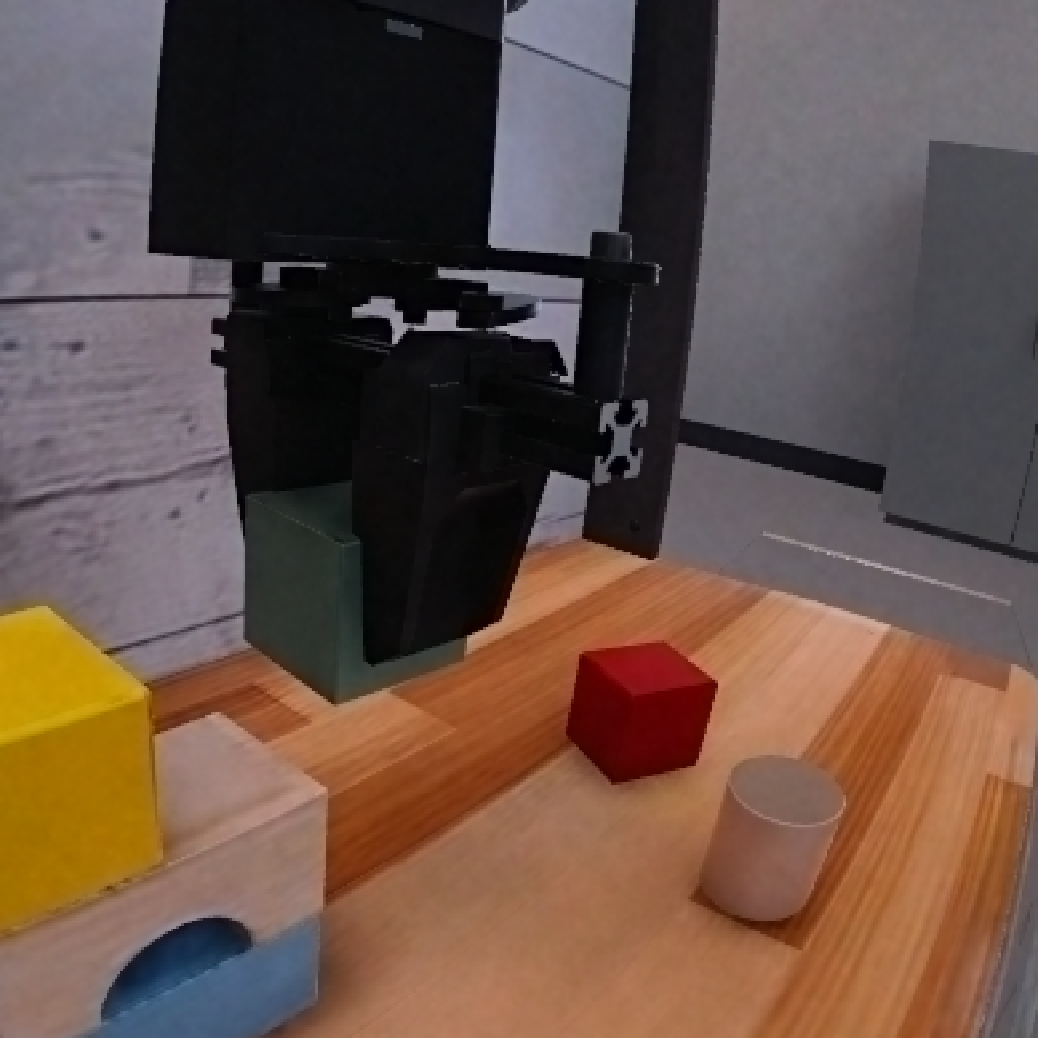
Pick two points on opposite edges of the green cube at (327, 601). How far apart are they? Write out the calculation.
Physical size ≈ 4.1 cm
Edges: (248, 493), (390, 688)
Size in the image = sqrt((390 - 248)^2 + (688 - 493)^2) = 241 px
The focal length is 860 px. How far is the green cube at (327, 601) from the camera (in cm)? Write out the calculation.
Distance = focal length * physical size / size in the image = 860 * 4.1 / 241 = 14.6 cm
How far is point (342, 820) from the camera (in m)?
0.203
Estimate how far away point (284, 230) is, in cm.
10.8
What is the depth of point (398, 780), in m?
0.223
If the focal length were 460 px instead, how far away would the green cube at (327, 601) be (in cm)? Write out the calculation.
Distance = focal length * physical size / size in the image = 460 * 4.1 / 241 = 7.8 cm
